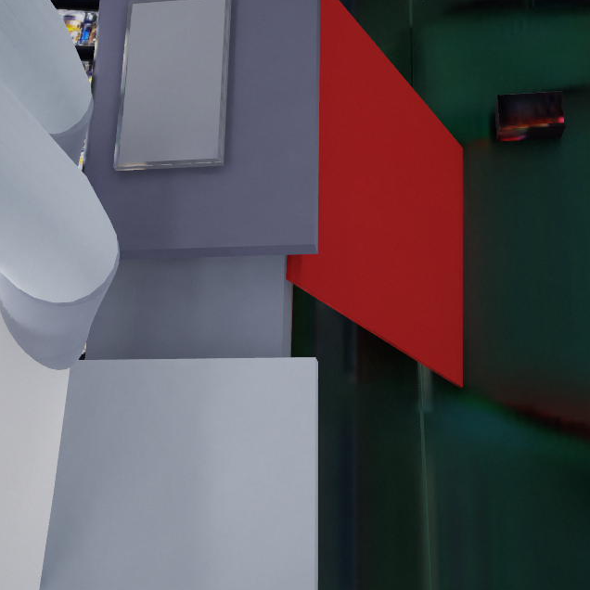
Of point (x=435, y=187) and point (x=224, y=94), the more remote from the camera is point (x=435, y=187).
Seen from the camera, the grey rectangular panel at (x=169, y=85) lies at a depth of 69.2 cm.
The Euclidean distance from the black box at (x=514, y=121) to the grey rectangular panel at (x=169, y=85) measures 61.0 cm.
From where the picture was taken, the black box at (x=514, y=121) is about 111.8 cm away.
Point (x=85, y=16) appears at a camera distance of 128.6 cm.
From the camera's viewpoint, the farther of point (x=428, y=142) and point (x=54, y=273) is point (x=428, y=142).
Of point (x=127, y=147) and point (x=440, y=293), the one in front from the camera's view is point (x=127, y=147).
